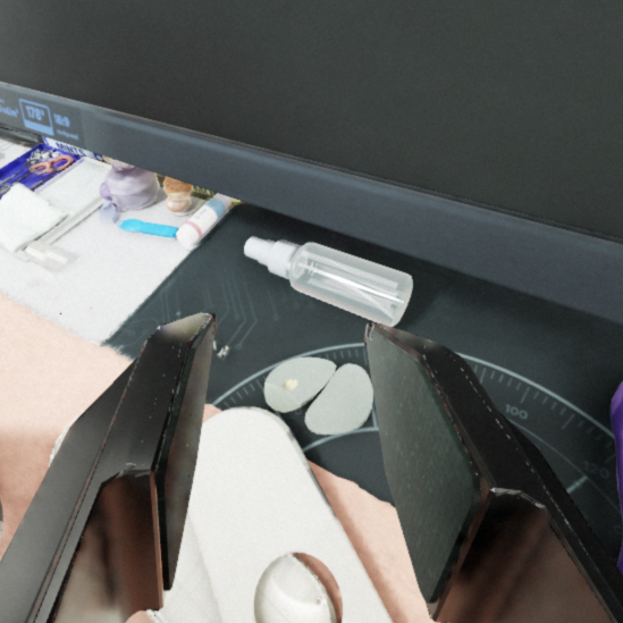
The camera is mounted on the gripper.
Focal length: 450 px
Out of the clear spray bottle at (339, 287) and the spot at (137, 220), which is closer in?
The clear spray bottle at (339, 287).

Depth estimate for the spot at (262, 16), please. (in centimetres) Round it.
12 centimetres.

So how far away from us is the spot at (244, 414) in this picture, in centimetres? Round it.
23 centimetres.

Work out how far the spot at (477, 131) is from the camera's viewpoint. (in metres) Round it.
0.11 metres.

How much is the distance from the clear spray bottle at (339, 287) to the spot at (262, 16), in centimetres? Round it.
16 centimetres.

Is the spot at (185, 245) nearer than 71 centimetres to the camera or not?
Yes.

